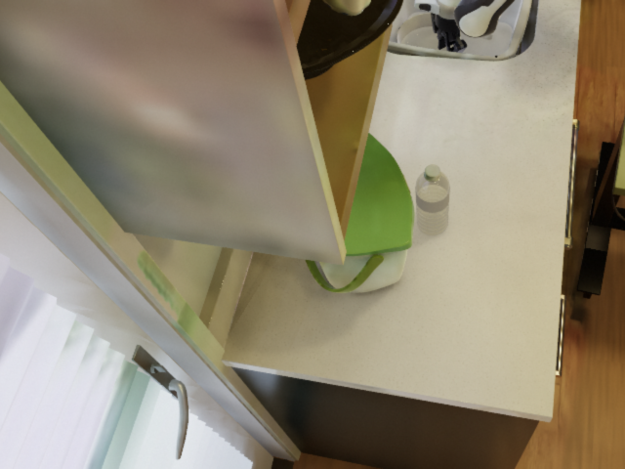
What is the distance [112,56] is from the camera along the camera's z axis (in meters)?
0.58

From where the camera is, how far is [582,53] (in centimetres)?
271.5

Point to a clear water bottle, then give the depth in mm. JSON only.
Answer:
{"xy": [426, 196], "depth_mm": 1267}

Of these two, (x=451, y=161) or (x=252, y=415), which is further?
(x=252, y=415)

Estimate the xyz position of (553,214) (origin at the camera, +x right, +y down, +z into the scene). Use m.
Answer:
(0.492, -0.041, 1.378)

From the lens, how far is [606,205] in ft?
6.79

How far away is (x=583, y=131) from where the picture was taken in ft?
8.32

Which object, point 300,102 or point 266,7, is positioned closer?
point 266,7

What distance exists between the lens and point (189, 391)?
4.615 ft

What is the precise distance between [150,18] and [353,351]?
89.2cm

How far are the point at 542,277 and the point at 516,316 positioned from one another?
0.319ft

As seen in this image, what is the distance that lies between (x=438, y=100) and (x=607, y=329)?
1.08 metres

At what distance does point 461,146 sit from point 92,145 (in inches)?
37.58

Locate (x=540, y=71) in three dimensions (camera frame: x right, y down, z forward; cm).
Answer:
(52.7, -37.6, 156.0)

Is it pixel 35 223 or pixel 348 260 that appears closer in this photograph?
pixel 35 223

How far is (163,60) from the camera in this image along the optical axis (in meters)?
0.57

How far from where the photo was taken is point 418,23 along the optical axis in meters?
1.92

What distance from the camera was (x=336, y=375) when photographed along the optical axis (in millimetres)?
1286
